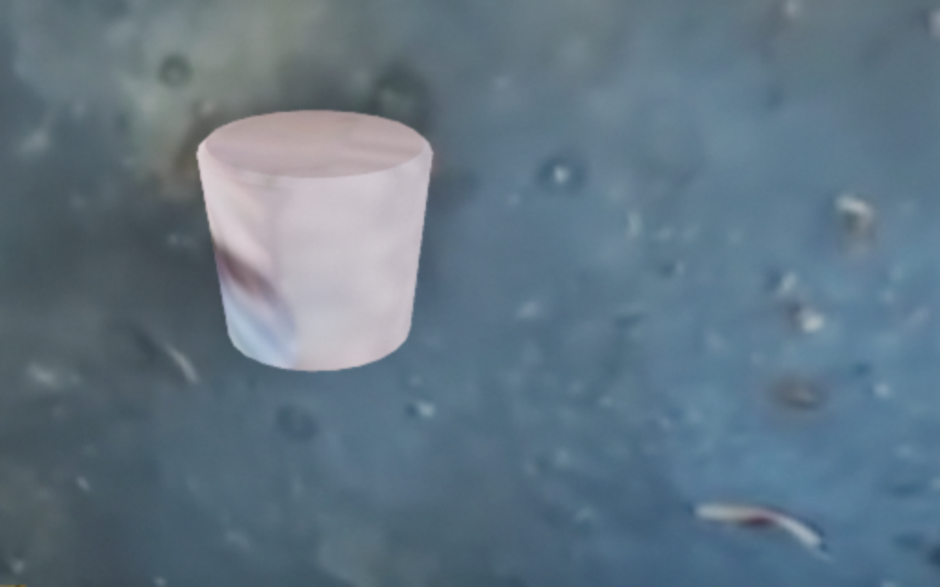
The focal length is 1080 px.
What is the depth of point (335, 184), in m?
0.255
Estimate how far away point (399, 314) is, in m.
0.287
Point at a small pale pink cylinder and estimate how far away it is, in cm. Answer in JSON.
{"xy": [279, 189], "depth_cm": 25.4}
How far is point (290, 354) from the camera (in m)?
0.278
